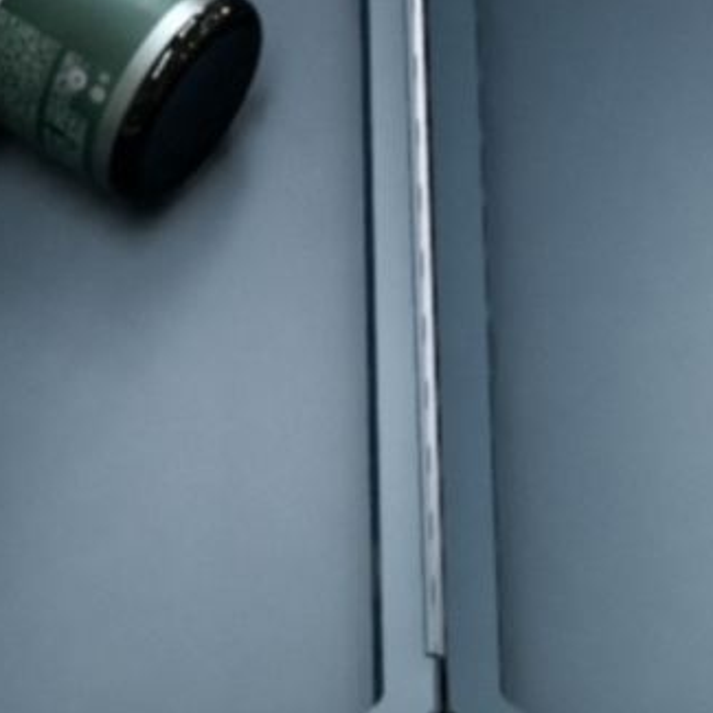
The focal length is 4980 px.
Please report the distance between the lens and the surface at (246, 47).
1.35 m.
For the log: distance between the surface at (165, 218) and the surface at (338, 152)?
0.05 m.
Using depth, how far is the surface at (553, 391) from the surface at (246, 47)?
0.13 m.
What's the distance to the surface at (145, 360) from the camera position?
1.33 m.
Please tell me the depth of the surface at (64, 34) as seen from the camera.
1.32 m.
